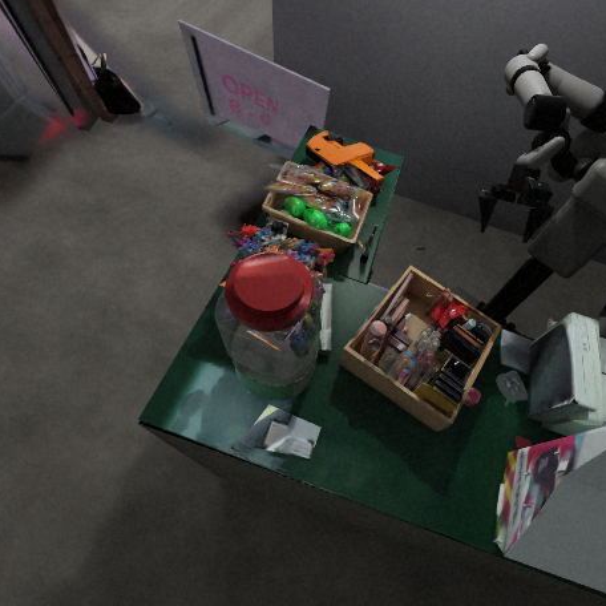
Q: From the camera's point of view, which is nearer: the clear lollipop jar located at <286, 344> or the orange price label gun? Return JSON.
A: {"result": "clear lollipop jar"}
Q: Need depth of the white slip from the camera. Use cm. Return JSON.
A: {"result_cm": 78.7}
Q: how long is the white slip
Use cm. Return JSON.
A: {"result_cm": 12.9}
